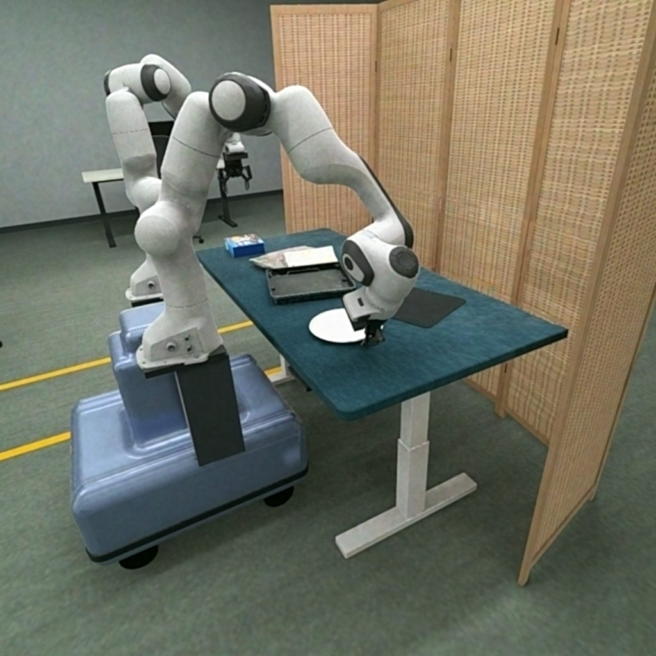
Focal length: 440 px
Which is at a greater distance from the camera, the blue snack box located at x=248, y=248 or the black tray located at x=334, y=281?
blue snack box
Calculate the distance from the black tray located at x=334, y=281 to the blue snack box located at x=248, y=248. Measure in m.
0.53
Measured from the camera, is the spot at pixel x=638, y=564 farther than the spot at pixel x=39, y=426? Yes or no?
no
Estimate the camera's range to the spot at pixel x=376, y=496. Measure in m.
1.63
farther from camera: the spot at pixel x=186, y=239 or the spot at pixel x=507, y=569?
spot at pixel x=507, y=569
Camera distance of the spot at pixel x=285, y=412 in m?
1.48
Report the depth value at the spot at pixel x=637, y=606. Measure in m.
1.24
